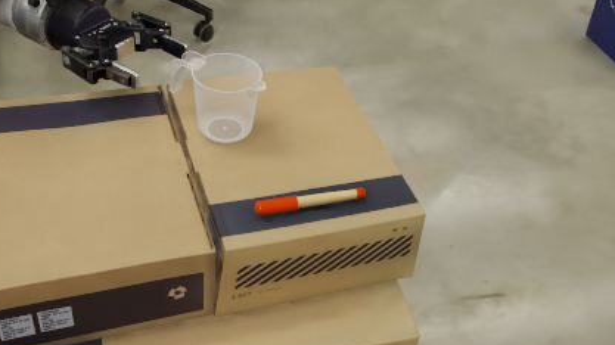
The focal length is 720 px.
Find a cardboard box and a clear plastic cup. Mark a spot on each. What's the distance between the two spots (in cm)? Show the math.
Cardboard box: pixel (112, 255), depth ~ 73.4 cm
Clear plastic cup: pixel (226, 89), depth ~ 91.5 cm
Gap across the image ~ 21.0 cm
Depth gap = 91.5 - 73.4 = 18.1 cm
Total distance = sqrt(gap across the image**2 + depth gap**2) = sqrt(21.0**2 + 18.1**2) = 27.7 cm
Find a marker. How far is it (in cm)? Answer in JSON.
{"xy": [316, 199], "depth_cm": 81.7}
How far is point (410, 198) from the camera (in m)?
0.857
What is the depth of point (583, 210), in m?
2.011
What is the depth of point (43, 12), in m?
0.919
